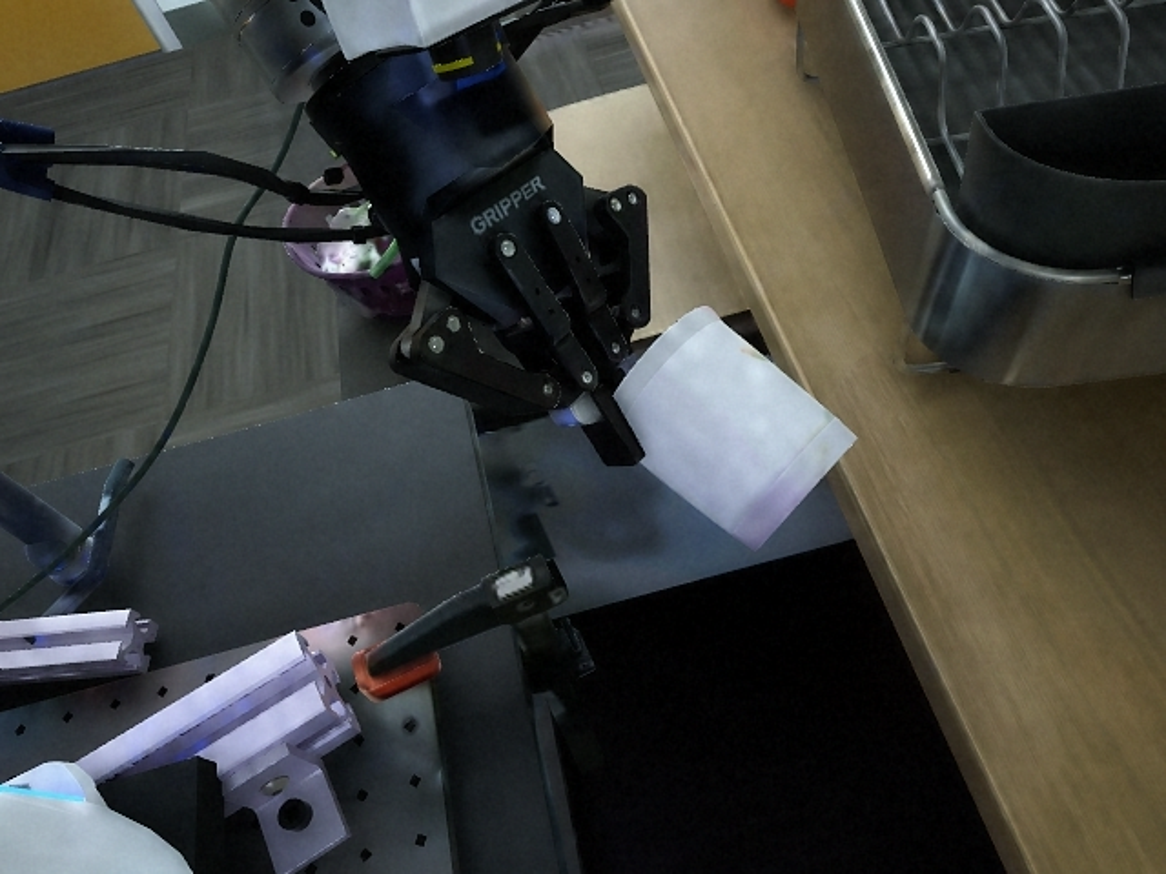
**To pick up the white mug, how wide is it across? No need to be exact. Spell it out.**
Eight centimetres.

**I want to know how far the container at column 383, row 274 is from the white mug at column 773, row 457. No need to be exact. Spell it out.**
Forty-eight centimetres.

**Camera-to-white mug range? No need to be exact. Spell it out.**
Thirty-one centimetres.

